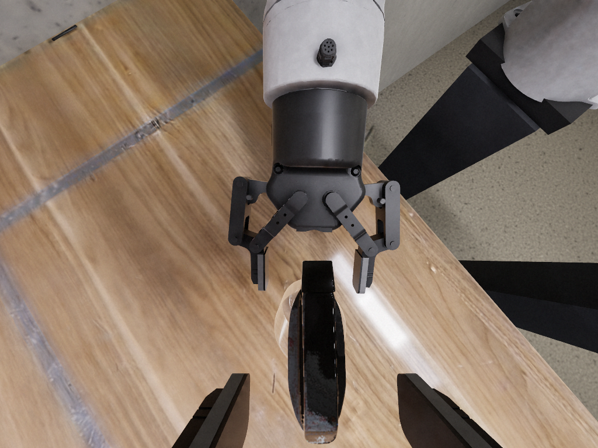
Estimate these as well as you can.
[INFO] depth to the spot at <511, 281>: 60.2 centimetres
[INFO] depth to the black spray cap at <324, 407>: 9.0 centimetres
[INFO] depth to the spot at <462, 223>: 117.1 centimetres
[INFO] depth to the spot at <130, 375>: 25.4 centimetres
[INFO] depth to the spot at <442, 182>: 120.8 centimetres
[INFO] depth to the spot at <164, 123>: 30.7 centimetres
